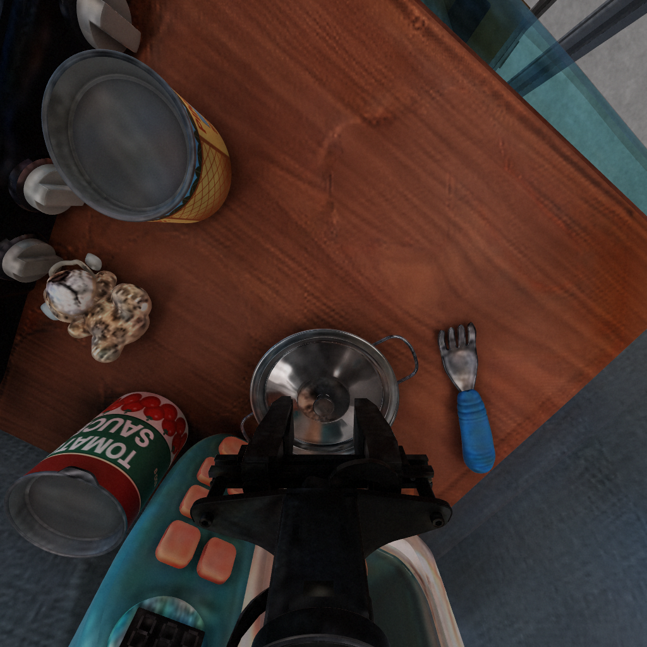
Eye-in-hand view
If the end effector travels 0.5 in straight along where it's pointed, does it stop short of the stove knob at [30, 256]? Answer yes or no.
Yes
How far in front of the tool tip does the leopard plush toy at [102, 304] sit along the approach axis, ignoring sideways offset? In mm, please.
Approx. 28 mm
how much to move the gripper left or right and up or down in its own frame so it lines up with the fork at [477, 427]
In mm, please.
116 mm right and 35 mm down
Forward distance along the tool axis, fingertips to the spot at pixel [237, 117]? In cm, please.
Approx. 5.0 cm
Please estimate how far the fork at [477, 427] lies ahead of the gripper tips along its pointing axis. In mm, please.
Approx. 35 mm
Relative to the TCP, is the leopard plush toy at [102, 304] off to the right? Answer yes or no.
No
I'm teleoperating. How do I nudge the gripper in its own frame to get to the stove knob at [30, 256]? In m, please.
0.179 m left, 0.091 m up and 0.031 m forward
